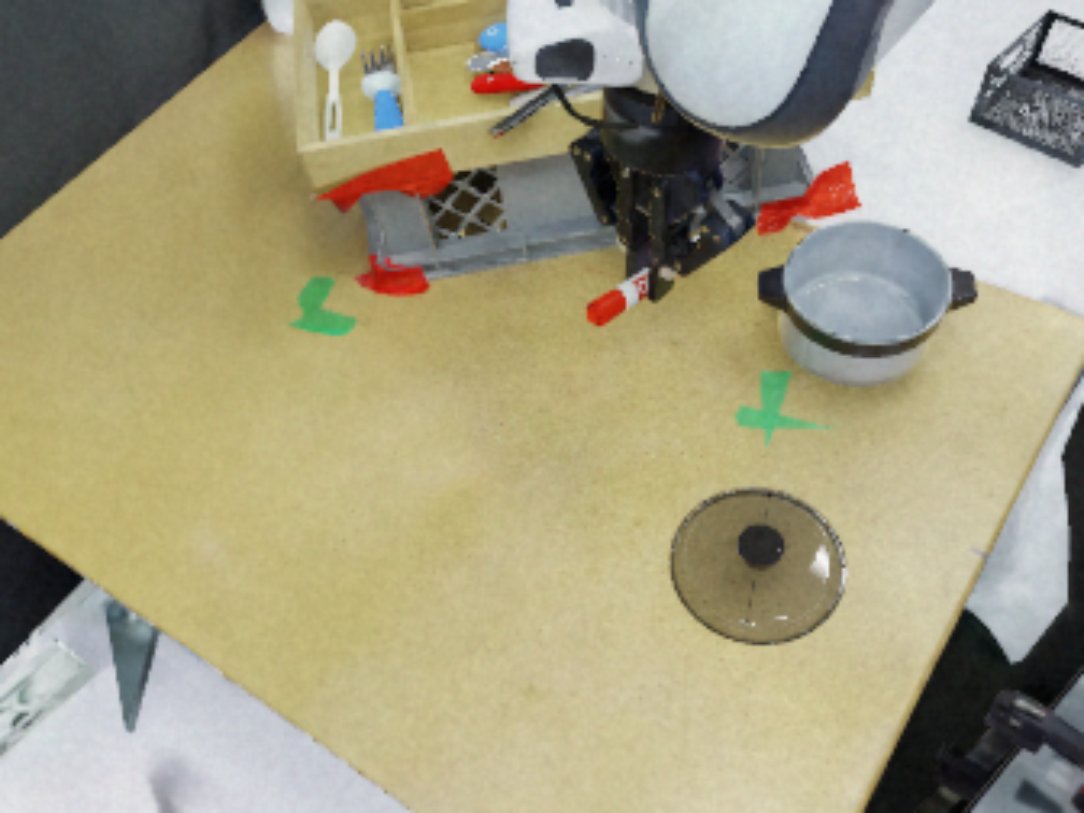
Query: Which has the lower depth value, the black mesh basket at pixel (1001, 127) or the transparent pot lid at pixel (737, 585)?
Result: In this photo, of the black mesh basket at pixel (1001, 127) and the transparent pot lid at pixel (737, 585), the one closer to the camera is the transparent pot lid.
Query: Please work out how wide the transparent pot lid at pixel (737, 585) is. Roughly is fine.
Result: To grasp the transparent pot lid at pixel (737, 585), the gripper must open about 12 centimeters.
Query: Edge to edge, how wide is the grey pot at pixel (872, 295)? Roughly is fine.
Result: Width-wise, the grey pot at pixel (872, 295) comes in at 14 centimeters.
